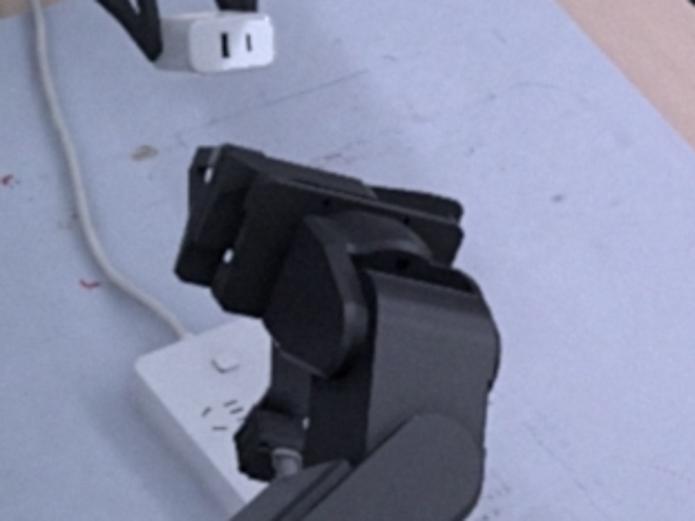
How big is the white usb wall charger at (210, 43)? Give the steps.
Physical span ≈ 5.7 cm
Edges: (163, 43), (277, 43)
Apparent span = 277 − 163 = 114 px
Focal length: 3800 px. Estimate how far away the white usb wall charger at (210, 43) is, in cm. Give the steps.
Distance = focal length × physical span ÷ apparent span = 3800 × 5.7 ÷ 114 = 190.0 cm
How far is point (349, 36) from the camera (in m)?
2.247
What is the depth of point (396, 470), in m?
1.567
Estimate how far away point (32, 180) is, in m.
2.123
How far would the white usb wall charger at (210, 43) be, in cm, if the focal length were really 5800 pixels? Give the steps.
Distance = focal length × physical span ÷ apparent span = 5800 × 5.7 ÷ 114 = 290.0 cm
